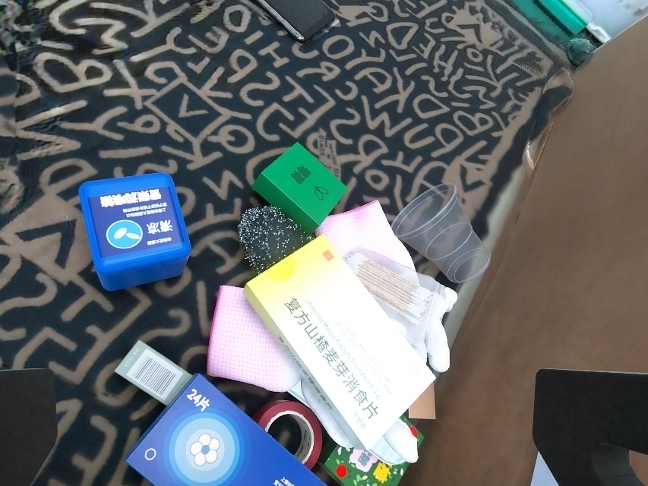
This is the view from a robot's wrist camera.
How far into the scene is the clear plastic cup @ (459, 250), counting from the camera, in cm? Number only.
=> 33.1
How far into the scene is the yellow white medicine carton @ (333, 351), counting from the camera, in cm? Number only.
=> 24.0
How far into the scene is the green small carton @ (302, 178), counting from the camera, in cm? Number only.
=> 30.9
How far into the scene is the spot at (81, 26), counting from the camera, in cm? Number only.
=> 30.4
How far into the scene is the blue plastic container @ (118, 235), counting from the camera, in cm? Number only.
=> 21.3
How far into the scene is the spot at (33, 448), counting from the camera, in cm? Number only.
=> 6.5
